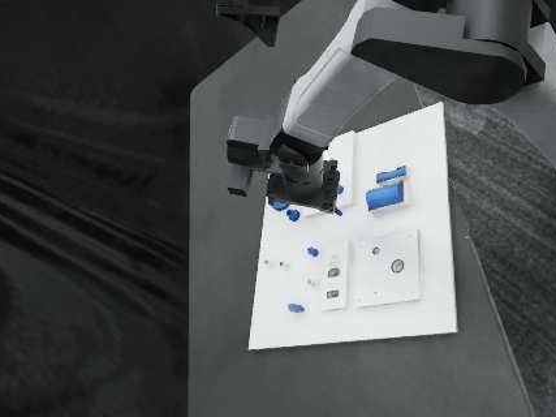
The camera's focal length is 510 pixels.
If I'm looking through this camera, how far away is the white task board located at x=360, y=295, in centimetres? Answer in JSON. Answer: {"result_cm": 79.0}
If I'm looking through this camera, how far away is point x=468, y=68, in centimetres? Answer in JSON. Answer: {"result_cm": 35.9}
From where this photo was taken, how far away is the thick blue cylinder located at x=378, y=196, in centimetres? Answer in JSON. Answer: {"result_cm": 81.4}
